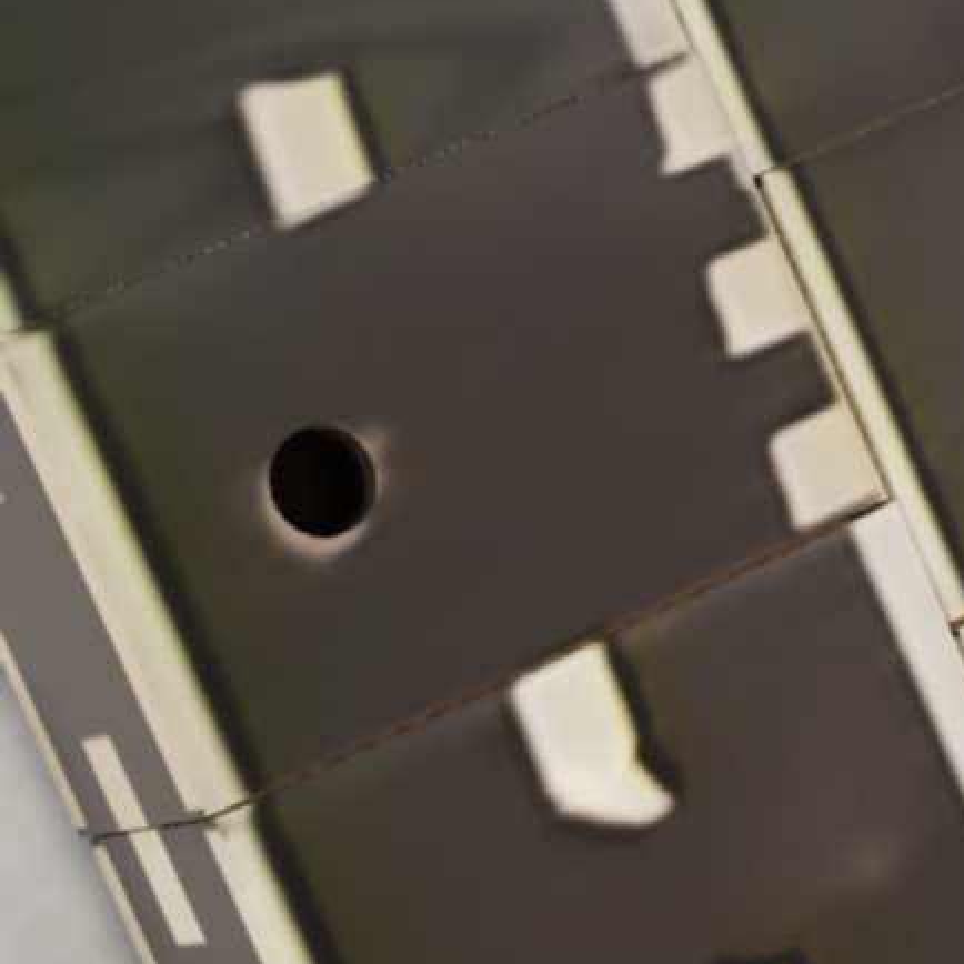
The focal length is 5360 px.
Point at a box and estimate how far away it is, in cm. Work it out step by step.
Position in the image: (236, 596)
Opposite edges: (291, 216), (489, 684)
Span in the image = √((489 − 291)² + (684 − 216)²) = 508 px
Physical span ≈ 13.3 cm
Distance from the camera = focal length × physical span ÷ span in the image = 5360 × 13.3 ÷ 508 = 140.3 cm
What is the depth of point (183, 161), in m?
1.39
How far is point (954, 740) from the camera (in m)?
1.48
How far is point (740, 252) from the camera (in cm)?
146.3
